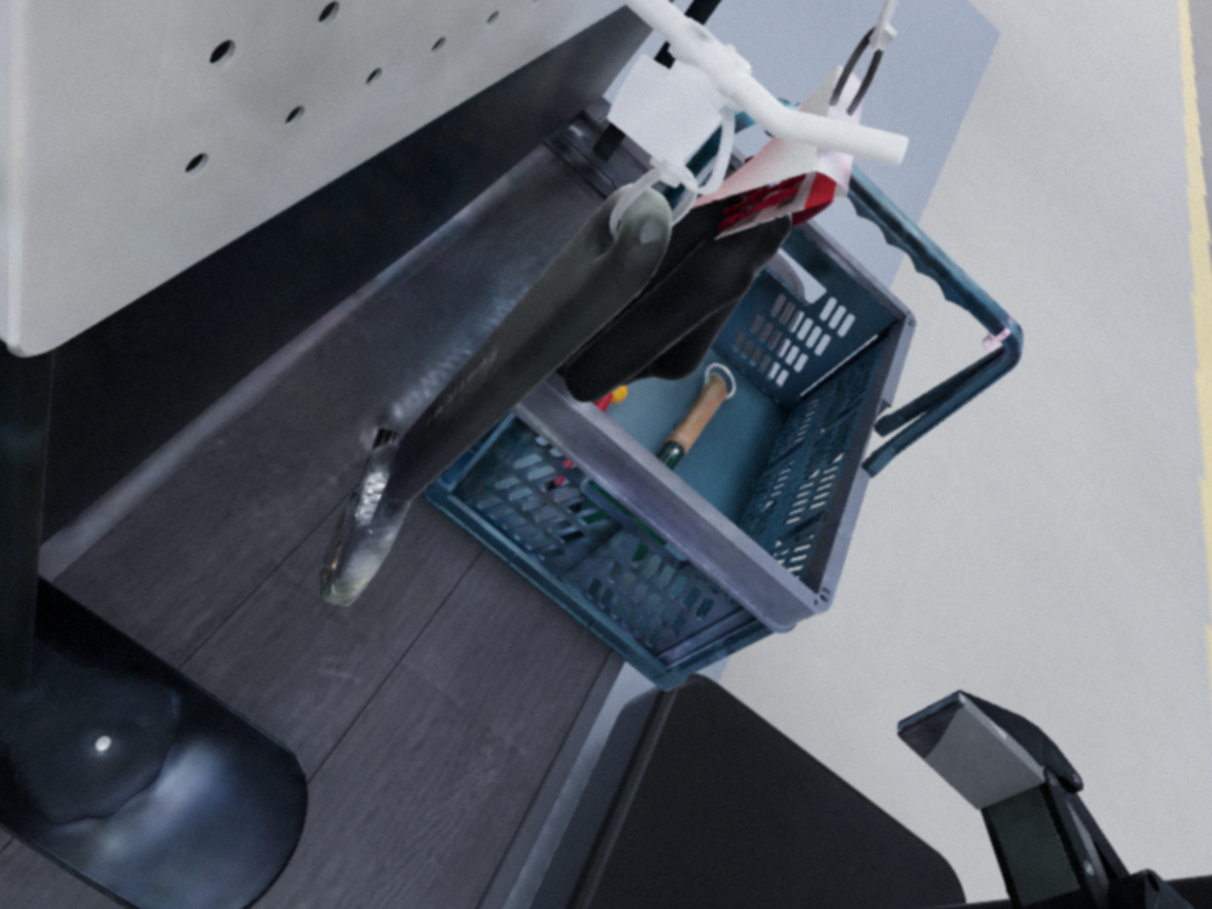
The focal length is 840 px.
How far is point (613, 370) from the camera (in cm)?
34.8
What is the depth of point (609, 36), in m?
0.672
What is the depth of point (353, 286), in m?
0.542
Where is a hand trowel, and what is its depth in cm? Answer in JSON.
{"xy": [713, 389], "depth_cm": 66.0}
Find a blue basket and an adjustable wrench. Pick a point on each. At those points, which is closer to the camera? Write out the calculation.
Blue basket: at (678, 636), depth ≈ 49.6 cm
Adjustable wrench: at (600, 282), depth ≈ 13.5 cm
Compare the depths: 13.5 < 49.6
Answer: adjustable wrench
